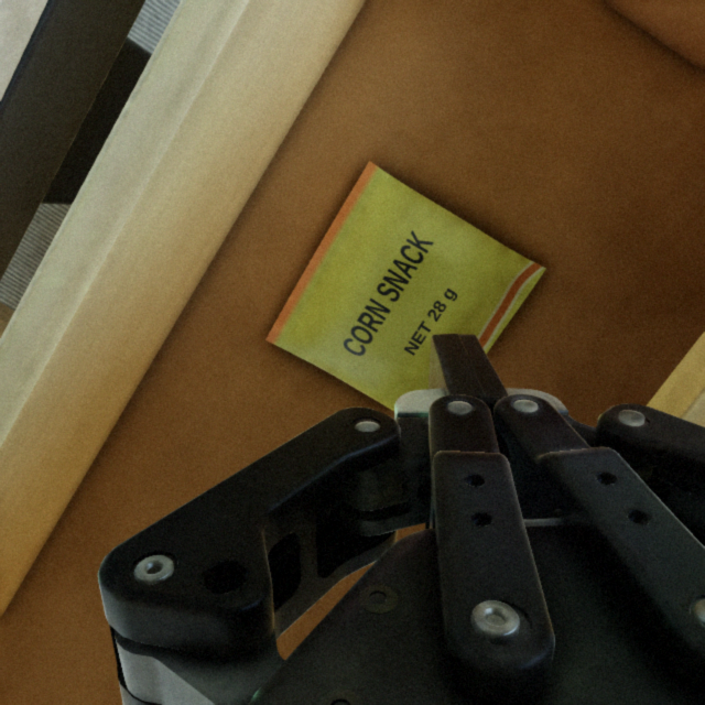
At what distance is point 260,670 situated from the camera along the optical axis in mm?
83

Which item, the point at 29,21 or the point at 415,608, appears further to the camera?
the point at 29,21

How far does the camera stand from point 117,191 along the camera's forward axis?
0.769 feet

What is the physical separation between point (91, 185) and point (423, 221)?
19.9 centimetres

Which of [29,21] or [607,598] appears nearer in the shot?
[607,598]

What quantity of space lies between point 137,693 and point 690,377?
0.176 m

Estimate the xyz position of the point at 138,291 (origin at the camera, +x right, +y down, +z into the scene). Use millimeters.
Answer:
(-97, -28, 303)

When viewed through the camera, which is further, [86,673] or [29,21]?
[86,673]

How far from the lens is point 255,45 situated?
0.252 m

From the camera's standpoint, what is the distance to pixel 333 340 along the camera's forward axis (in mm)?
397

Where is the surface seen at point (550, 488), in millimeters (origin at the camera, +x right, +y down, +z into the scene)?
(31, 21, 105)

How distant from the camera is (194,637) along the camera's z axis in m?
0.084

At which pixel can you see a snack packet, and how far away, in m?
(338, 306), 0.394 m

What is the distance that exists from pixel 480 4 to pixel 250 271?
0.201 meters

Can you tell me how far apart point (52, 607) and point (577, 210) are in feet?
1.427

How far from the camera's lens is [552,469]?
103mm

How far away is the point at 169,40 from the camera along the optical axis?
223mm

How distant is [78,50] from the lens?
26.8 centimetres
